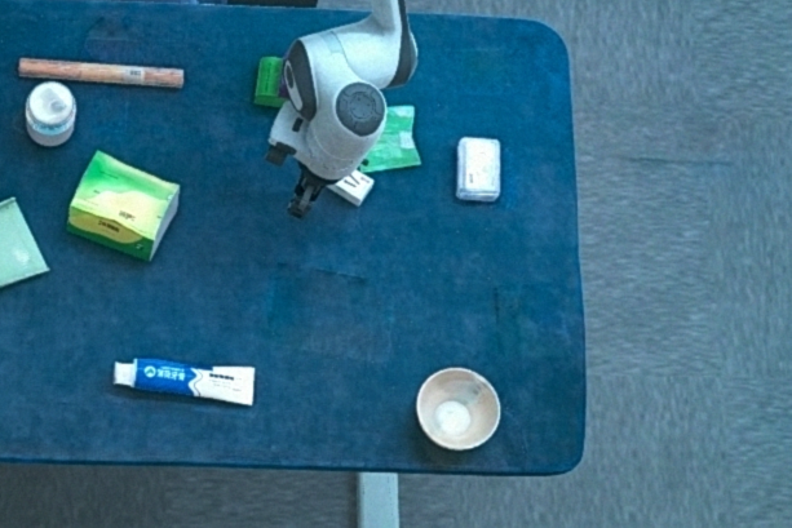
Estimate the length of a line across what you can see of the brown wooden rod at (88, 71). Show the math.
True size ~ 24.2 cm
Opposite edges: (19, 67), (183, 78)
Size in the image = sqrt((183 - 19)**2 + (78 - 67)**2) = 164 px
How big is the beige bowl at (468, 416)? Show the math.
True size ~ 11.5 cm
Opposite edges: (458, 367), (458, 449)
Size in the image = 449 - 367 = 82 px
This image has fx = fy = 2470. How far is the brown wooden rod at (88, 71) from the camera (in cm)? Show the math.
Depth = focal length * true size / size in the image = 2470 * 24.2 / 164 = 364.5 cm
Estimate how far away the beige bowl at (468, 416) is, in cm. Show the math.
Depth = focal length * true size / size in the image = 2470 * 11.5 / 82 = 346.4 cm
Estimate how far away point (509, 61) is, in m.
3.756
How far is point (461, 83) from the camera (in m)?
3.734
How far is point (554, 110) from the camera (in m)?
3.735
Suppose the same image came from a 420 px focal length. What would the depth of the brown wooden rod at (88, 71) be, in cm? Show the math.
Depth = focal length * true size / size in the image = 420 * 24.2 / 164 = 62.0 cm
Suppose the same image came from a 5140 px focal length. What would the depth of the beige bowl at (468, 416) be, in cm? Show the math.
Depth = focal length * true size / size in the image = 5140 * 11.5 / 82 = 720.9 cm
